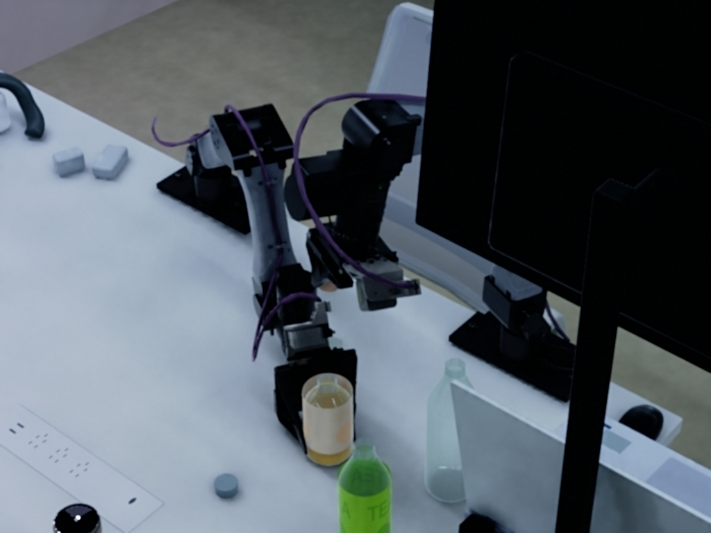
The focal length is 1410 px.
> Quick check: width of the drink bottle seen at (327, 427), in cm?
approximately 7 cm
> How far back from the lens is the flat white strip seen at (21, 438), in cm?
approximately 196 cm
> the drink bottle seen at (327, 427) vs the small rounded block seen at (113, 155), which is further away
the small rounded block
